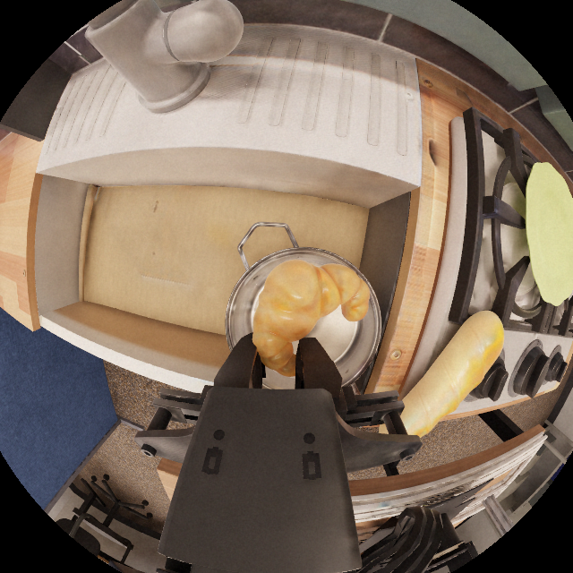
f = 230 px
- Tell me how far into the scene the croissant at column 286, row 304 sits, measured from the camera. Answer in a sentence.
- The croissant at column 286, row 304 has a depth from the camera of 9.1 cm.
- The bread at column 475, row 338 is how far from the camera? Answer in a sentence.
- The depth of the bread at column 475, row 338 is 8.3 cm.
- How far back from the lens is point column 235, row 508? Answer in a sentence.
- The estimated depth of point column 235, row 508 from the camera is 2.1 cm.
- In three-dimensional space, how far apart are point column 132, row 445 and the croissant at column 286, row 304? Answer in a sentence.
- Taking depth into account, point column 132, row 445 and the croissant at column 286, row 304 are 140.2 cm apart.
